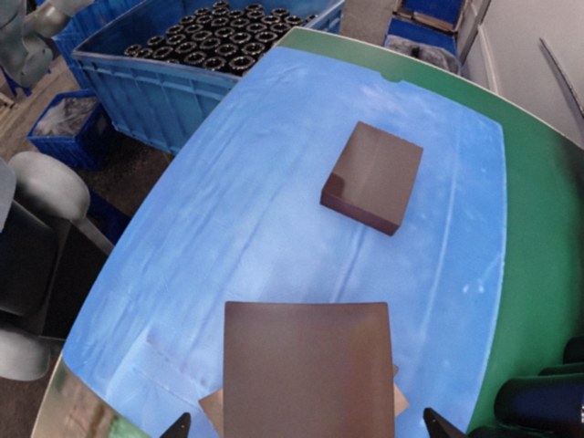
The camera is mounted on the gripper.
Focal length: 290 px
Query: Quick check: how far is the surface at (330, 337) from the surface at (58, 316)? (in cm) Round it.
Result: Looks like 35cm.
Query: Where along the depth axis is the sanding sponge at (354, 192), counting from the camera? (in cm) Round it.
Result: The sanding sponge at (354, 192) sits about 24cm away.
Query: Check if the surface at (283, 394) is closer to camera than the surface at (220, 77).
Result: yes
Query: Hey, which is nearer the camera, the surface at (330, 337) or the surface at (58, 316)?
Result: The surface at (330, 337) is closer.
Query: Along the viewing direction, how far away is the surface at (116, 399)? (in cm) Round it.
Result: I'd say 18cm.
Query: At what distance from the camera does the surface at (496, 98) appear? (in cm) Round it.
Result: Around 36cm.
Query: From this vantage point, how far off is the surface at (348, 376)? (in cm) Round it.
Result: Depth: 11cm.
